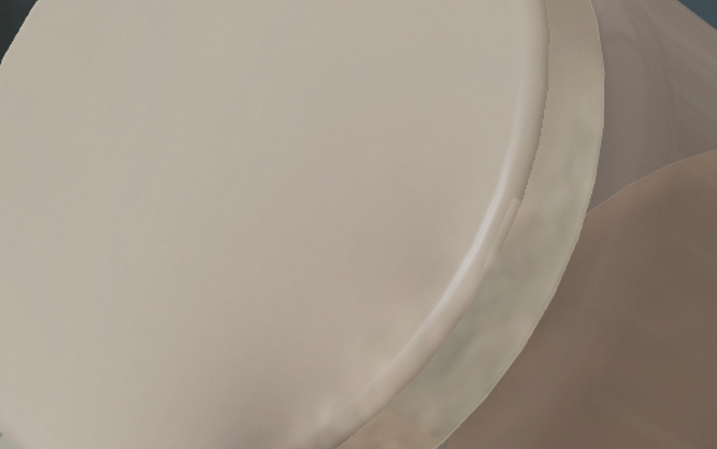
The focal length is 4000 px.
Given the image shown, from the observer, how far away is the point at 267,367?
542 millimetres

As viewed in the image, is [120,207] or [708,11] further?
[708,11]

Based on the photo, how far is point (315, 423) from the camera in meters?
0.533

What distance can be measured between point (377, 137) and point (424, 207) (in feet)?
0.050

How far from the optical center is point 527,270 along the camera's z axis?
1.747 ft

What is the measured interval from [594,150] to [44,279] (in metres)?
0.086

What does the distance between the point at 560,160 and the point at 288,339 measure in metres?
0.044

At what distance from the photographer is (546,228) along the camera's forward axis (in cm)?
53.3

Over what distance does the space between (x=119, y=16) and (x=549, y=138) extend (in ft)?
0.270

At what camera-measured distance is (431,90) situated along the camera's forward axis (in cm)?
54.2

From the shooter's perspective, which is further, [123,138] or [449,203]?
[123,138]

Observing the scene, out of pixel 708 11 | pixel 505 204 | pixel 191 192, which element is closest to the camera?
pixel 505 204

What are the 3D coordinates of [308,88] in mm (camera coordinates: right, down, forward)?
(-7, -19, 557)

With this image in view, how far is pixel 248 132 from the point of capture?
1.839 feet

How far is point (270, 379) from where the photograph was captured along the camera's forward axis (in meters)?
0.541

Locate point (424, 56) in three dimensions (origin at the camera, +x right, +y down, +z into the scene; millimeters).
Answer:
(9, -23, 546)

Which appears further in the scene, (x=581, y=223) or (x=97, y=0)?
(x=97, y=0)

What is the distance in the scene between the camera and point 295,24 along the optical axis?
1.847ft

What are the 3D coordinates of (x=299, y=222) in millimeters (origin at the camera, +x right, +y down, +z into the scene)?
(-8, 0, 548)

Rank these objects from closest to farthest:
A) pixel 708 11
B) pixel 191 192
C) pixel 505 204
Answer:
pixel 505 204 → pixel 191 192 → pixel 708 11

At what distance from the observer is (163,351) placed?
55.5 cm

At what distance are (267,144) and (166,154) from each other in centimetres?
1.9
